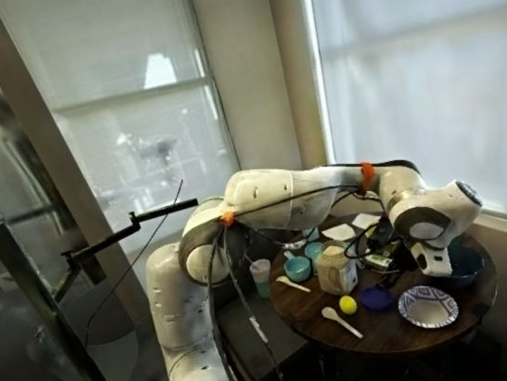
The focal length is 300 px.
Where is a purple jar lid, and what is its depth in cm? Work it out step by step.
Position in the image: (377, 299)
Edges: (360, 299), (391, 299)
Span in the image = 391 − 360 = 31 px
True span ≈ 9.3 cm
Distance = focal length × true span ÷ span in the image = 300 × 9.3 ÷ 31 = 90.0 cm
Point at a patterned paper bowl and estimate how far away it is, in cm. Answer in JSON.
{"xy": [426, 299], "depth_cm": 87.4}
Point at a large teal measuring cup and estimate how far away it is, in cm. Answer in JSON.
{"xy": [299, 264], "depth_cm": 111.5}
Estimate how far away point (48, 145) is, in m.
1.654
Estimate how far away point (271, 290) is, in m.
1.051
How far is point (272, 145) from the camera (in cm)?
243.4
